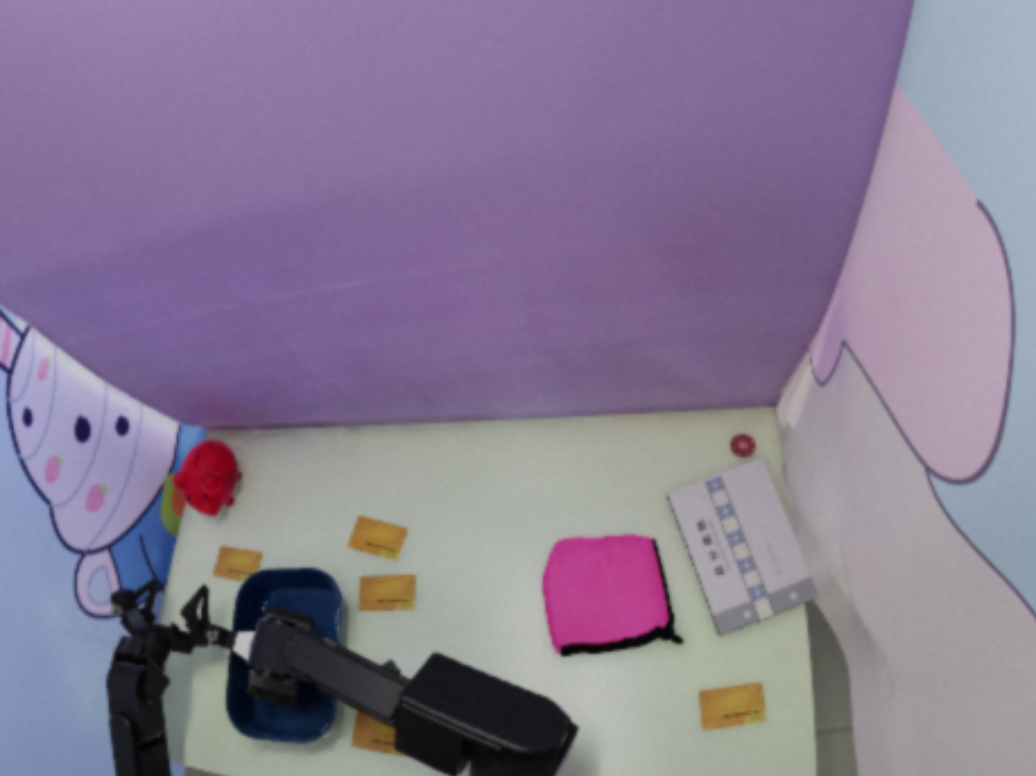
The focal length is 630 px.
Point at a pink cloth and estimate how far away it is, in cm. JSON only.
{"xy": [605, 609], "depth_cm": 81.3}
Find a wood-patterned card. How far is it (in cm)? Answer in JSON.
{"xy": [724, 702], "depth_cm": 72.1}
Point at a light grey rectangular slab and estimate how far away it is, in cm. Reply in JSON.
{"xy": [747, 587], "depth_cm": 79.0}
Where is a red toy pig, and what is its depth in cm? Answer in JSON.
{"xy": [218, 464], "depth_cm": 96.1}
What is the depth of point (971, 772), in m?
0.442
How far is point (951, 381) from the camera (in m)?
0.397
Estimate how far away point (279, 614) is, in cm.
80.6
